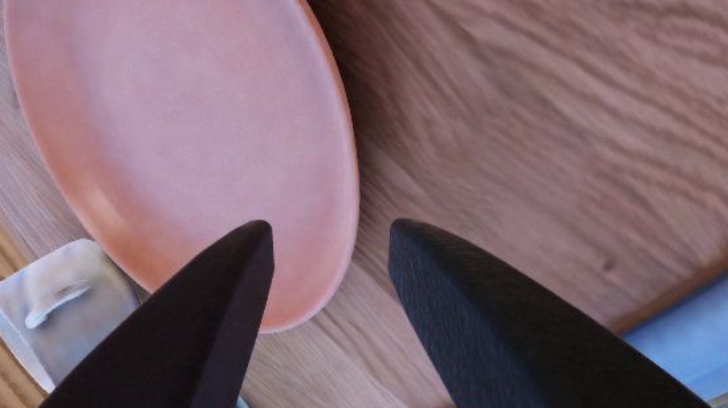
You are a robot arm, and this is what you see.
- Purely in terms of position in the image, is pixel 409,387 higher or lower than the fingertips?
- In the image, pixel 409,387 appears lower than the fingertips.
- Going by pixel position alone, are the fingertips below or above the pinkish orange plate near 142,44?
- The fingertips appear below the pinkish orange plate near 142,44 in the image.
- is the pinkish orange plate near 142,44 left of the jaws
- yep
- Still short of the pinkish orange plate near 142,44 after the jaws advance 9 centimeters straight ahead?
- yep
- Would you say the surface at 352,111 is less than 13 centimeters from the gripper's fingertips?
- yep
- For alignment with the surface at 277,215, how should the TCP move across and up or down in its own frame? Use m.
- The gripper should go 0.016 meters left and 0.034 meters down.
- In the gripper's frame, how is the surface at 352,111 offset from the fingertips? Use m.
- The fingertips will meet the surface at 352,111 after a gripper-frame move of 0.010 meters right, 0.012 meters up and 0.071 meters forward.
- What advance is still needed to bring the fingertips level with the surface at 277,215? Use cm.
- 9.4 centimeters or so.
